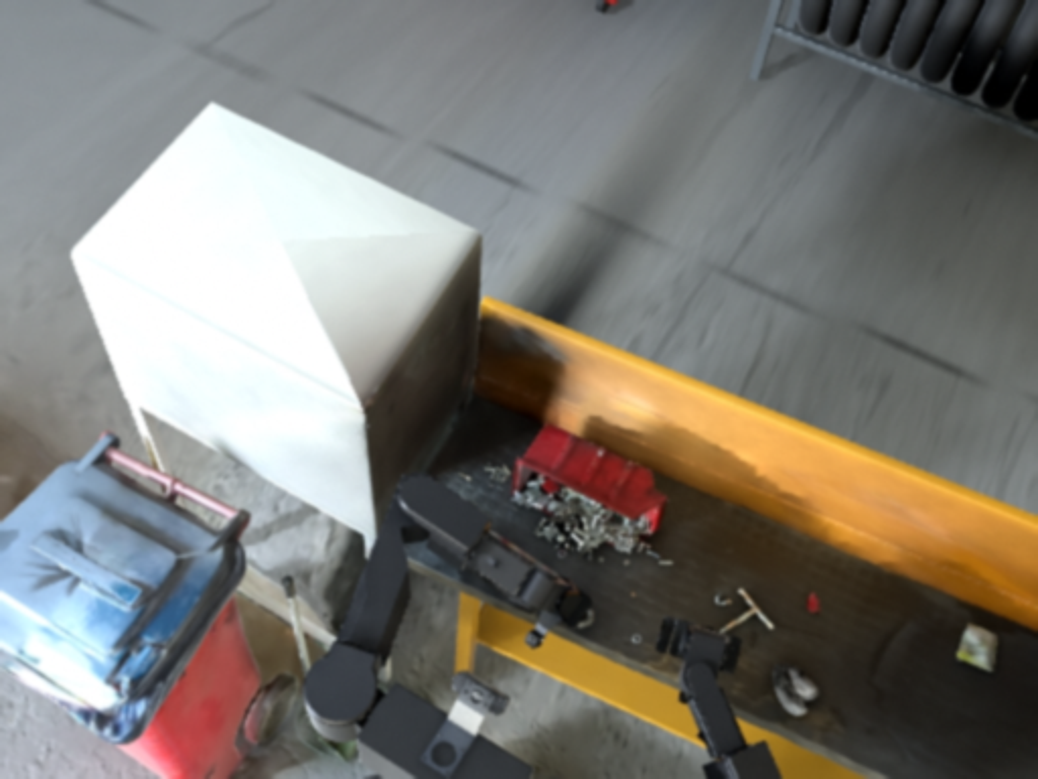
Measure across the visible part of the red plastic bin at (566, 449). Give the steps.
True size ≈ 30.2 cm
Edges: (525, 456), (666, 508)
Size in pixels = √((666 - 525)² + (508 - 456)²) = 150 px
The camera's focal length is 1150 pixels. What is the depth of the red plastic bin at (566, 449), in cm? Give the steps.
Depth = focal length × true size / size in pixels = 1150 × 30.2 / 150 = 231.5 cm
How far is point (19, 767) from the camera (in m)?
3.000
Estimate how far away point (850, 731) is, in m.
2.174
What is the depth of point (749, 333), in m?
4.008
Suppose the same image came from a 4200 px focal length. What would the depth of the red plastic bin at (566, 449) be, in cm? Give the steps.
Depth = focal length × true size / size in pixels = 4200 × 30.2 / 150 = 845.6 cm
